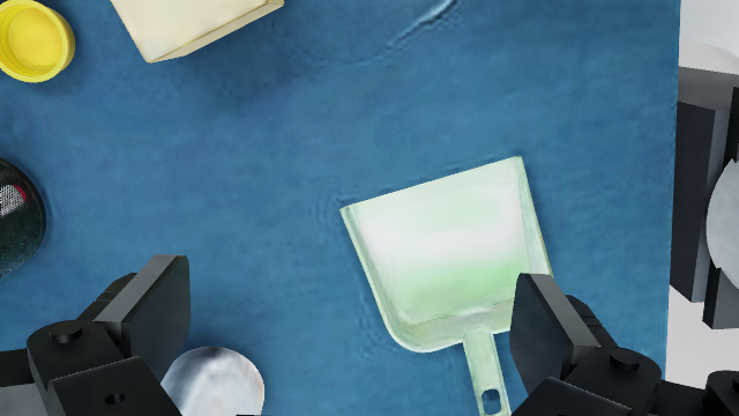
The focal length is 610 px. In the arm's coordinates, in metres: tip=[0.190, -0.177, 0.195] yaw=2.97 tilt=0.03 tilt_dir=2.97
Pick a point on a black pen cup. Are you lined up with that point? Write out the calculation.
Black pen cup: pixel (35, 207)
Going straight down, the gripper lands at: (352, 125)
Offset right in the image ~ -0.208 m
Offset up in the image ~ -0.064 m
Image right, in the arm's axes = (cos(yaw), sin(yaw)) = (cos(2.97), sin(2.97)) = (-0.985, 0.171)
Image up, in the arm's axes = (-sin(yaw), cos(yaw)) = (-0.171, -0.985)
Move = offset right * image right + offset up * image up = -0.208 * (-0.985, 0.171) + (-0.064) * (-0.171, -0.985) = (0.216, 0.027) m
New position = tip + move = (0.190, -0.177) + (0.216, 0.027) = (0.406, -0.150) m
Distance to move = sqrt(0.216**2 + 0.027**2) = 0.218 m
Lined up (within 0.02 m)? 0.218 >= 0.02, so no
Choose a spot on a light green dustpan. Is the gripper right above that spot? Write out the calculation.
Light green dustpan: pixel (448, 244)
Going straight down, the gripper lands at: (352, 125)
Offset right in the image ~ 0.070 m
Offset up in the image ~ -0.078 m
Image right, in the arm's axes = (cos(yaw), sin(yaw)) = (cos(2.97), sin(2.97)) = (-0.985, 0.171)
Image up, in the arm's axes = (-sin(yaw), cos(yaw)) = (-0.171, -0.985)
Move = offset right * image right + offset up * image up = 0.070 * (-0.985, 0.171) + (-0.078) * (-0.171, -0.985) = (-0.056, 0.089) m
New position = tip + move = (0.190, -0.177) + (-0.056, 0.089) = (0.134, -0.088) m
Distance to move = sqrt((-0.056)**2 + 0.089**2) = 0.105 m
Lined up (within 0.02 m)? 0.105 >= 0.02, so no
